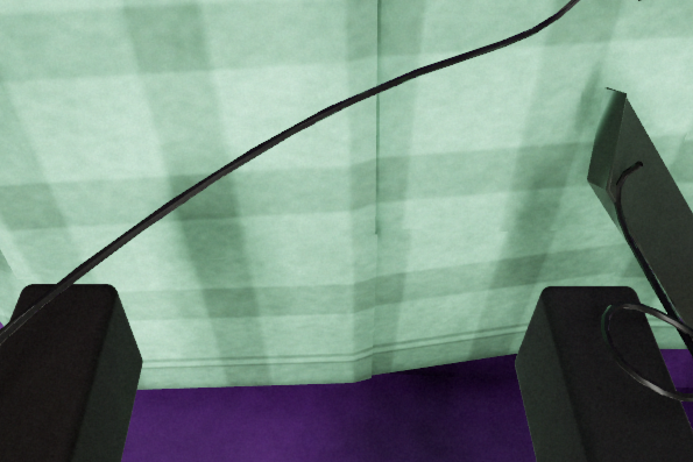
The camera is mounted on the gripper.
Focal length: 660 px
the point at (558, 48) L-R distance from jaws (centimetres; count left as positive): -4.7
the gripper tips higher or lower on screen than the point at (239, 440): higher
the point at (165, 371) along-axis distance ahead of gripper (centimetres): 3.6
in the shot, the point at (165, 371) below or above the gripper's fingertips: below
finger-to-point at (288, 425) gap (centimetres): 14.9
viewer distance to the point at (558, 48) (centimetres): 13.6
